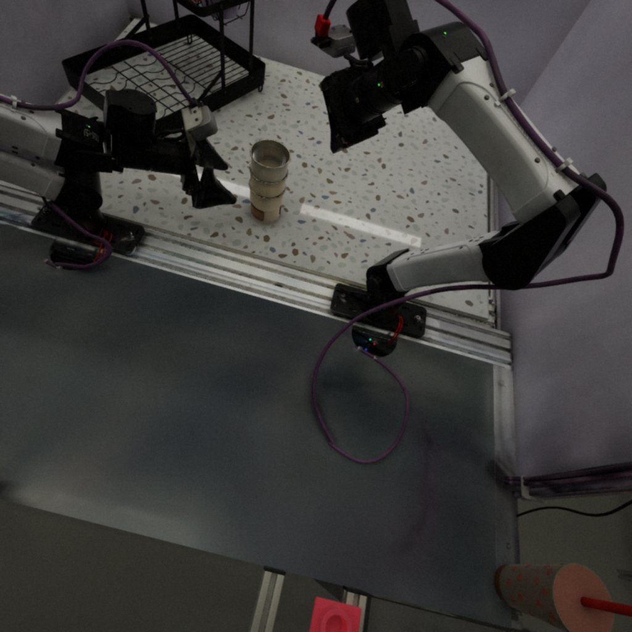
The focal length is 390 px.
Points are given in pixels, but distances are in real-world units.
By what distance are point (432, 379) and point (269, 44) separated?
3.546 feet

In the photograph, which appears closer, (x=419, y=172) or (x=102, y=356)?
(x=102, y=356)

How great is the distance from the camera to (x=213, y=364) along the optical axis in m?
0.70

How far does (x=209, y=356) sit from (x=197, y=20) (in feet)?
3.22

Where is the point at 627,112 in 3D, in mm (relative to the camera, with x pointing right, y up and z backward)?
(551, 360, -683)

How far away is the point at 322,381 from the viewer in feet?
2.35

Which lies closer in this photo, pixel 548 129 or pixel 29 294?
pixel 29 294

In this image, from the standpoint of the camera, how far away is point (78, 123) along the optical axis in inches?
23.67

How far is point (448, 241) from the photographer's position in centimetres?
94.6

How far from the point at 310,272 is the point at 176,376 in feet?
1.15

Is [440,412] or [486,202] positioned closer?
[440,412]

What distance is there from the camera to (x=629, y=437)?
509 mm

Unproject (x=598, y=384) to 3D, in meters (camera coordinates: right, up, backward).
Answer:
(0.425, -0.102, -0.581)

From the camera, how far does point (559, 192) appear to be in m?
0.39

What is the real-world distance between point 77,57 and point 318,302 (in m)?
0.82

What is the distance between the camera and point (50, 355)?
0.66 m

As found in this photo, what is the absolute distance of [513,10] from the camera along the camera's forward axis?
3.158 feet
